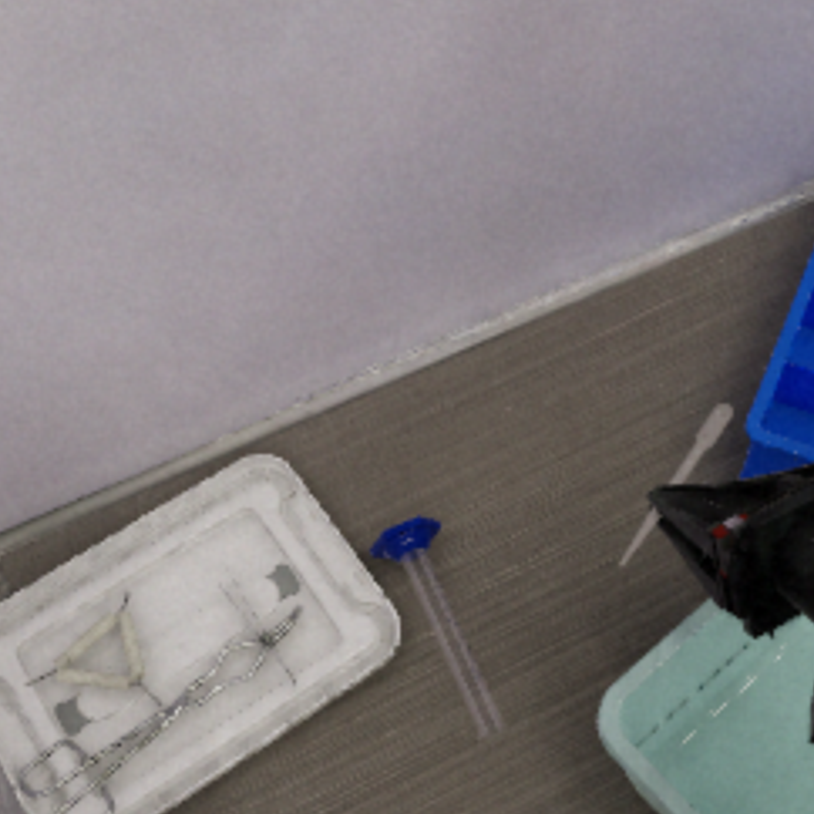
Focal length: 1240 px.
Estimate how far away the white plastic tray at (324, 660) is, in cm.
89.8
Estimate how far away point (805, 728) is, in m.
0.900
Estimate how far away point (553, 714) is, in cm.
91.7
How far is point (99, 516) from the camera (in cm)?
101.0
